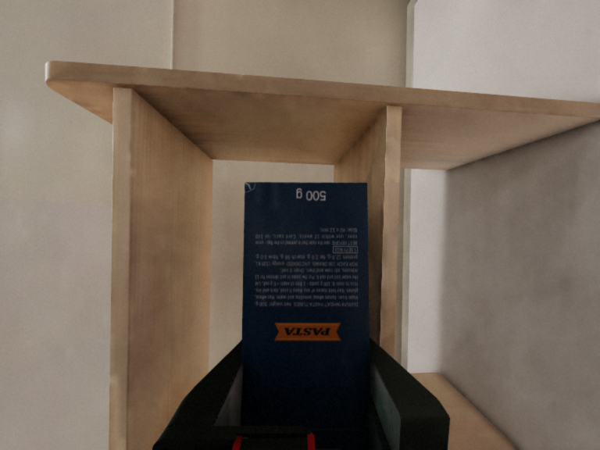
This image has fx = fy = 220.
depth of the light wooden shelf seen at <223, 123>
23.1 cm
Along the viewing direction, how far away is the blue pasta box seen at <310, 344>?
12.6 cm
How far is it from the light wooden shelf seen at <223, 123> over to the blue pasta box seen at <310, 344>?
22.1 cm
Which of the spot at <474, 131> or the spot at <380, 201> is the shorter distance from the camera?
the spot at <380, 201>
